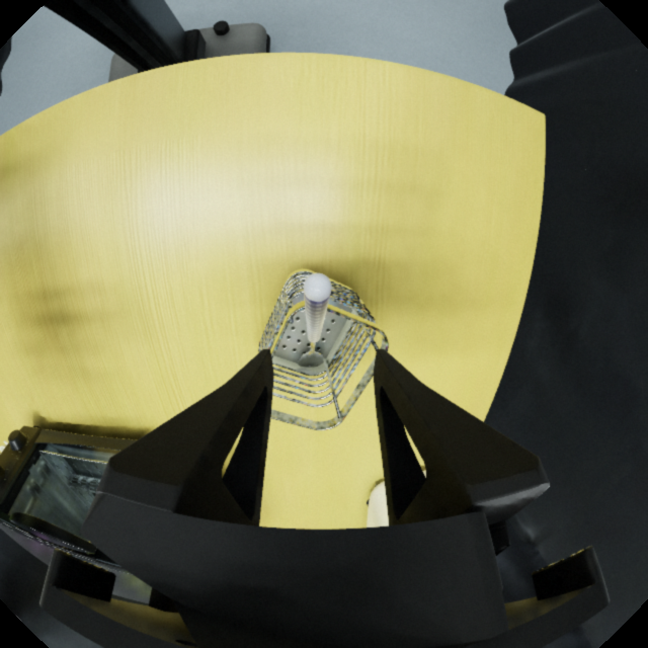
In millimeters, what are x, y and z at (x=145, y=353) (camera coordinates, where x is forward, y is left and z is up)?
(290, 204, -34)

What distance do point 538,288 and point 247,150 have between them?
34.39 inches

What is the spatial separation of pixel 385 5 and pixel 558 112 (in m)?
0.702

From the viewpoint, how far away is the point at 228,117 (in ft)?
0.673

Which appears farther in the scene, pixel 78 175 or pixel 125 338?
pixel 125 338

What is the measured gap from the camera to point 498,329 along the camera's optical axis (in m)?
0.341

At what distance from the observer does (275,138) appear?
22.0cm

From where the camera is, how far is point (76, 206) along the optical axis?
0.685ft

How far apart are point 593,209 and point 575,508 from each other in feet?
2.440

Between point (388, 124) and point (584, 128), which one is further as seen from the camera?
point (584, 128)

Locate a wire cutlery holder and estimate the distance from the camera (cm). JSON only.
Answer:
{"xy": [293, 339], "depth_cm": 29.4}

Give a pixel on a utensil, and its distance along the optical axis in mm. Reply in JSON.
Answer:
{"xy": [316, 290], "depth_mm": 130}

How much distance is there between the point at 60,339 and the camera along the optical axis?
26.5 centimetres

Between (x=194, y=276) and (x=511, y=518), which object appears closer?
(x=194, y=276)

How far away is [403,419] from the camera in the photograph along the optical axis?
0.075 m

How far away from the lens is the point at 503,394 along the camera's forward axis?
0.727 m

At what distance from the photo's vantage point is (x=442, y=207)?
26.5cm

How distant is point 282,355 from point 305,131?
0.724 ft

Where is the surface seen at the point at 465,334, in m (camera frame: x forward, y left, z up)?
(0.336, -0.176, -0.013)
